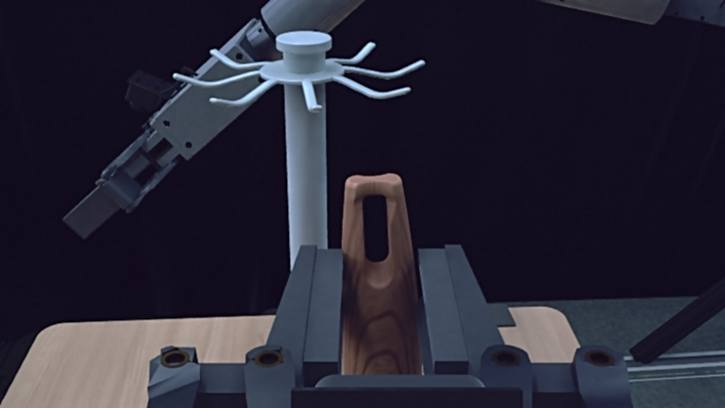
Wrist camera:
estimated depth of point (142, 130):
1.68 m
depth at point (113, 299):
2.00 m
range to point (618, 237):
1.98 m
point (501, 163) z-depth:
1.82 m
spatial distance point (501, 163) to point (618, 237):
0.41 m
